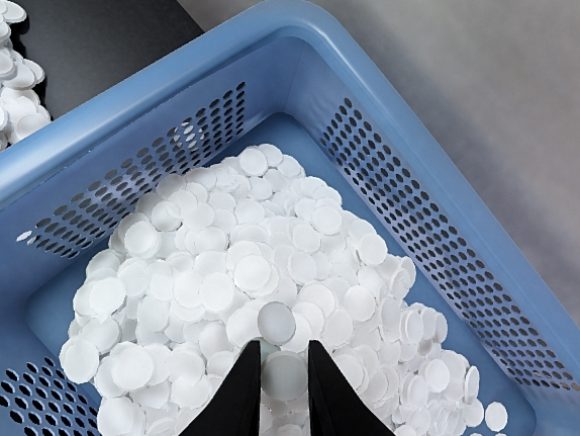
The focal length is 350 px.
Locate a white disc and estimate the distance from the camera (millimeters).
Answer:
(280,368), 106 millimeters

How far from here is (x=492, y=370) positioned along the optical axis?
21.4 cm

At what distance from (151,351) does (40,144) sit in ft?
0.267

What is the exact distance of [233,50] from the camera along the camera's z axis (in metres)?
0.132

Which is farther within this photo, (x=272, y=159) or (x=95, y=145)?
(x=272, y=159)

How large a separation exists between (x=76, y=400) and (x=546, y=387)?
0.235m

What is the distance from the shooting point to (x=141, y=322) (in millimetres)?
142

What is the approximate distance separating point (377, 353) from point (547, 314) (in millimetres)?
73

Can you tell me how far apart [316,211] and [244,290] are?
0.053 meters

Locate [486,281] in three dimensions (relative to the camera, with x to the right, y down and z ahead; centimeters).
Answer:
(9.8, 3.2, 18.0)

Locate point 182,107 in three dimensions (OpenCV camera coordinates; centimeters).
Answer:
(-4.2, -4.3, 13.5)

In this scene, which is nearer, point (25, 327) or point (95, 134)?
point (95, 134)

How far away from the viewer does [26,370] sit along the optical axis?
0.133 metres

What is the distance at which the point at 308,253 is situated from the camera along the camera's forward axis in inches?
6.03

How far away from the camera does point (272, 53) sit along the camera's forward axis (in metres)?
0.151

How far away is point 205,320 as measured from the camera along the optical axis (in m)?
0.139

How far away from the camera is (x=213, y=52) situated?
13.0cm

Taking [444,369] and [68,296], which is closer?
[68,296]
